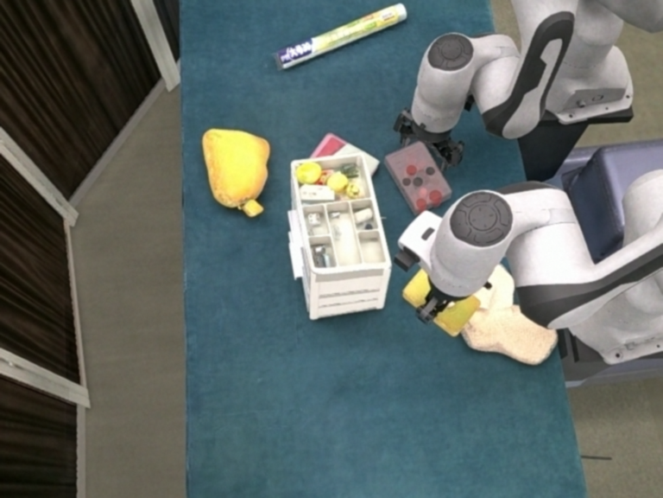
Say the depth of the spot at pixel (270, 393). Give it in meters. Tell me briefly.
=> The depth is 1.3 m.
Say the depth of the white drawer organizer near (369, 257). Give it in meters. Tell me briefly.
=> The depth is 1.1 m.
Say the depth of the yellow plush toy near (228, 150). Give it in meters. Tell me briefly.
=> The depth is 1.3 m.
Say the depth of the spot at pixel (450, 113). Give it in meters. Tell me briefly.
=> The depth is 1.2 m.
Say the depth of the spot at pixel (624, 121). Give it in meters. Tell me briefly.
=> The depth is 1.4 m.
Say the depth of the spot at pixel (398, 49). Give it in meters. Tell me briefly.
=> The depth is 1.5 m.
Seen from the camera, which is farther off, the spot at pixel (321, 118) or the spot at pixel (428, 495)? Tell me briefly.
=> The spot at pixel (321, 118), I'd say.
The yellow plush toy near (228, 150) is how far from the white drawer organizer near (369, 257) (meters)? Tell me briefly.
=> The distance is about 0.4 m.
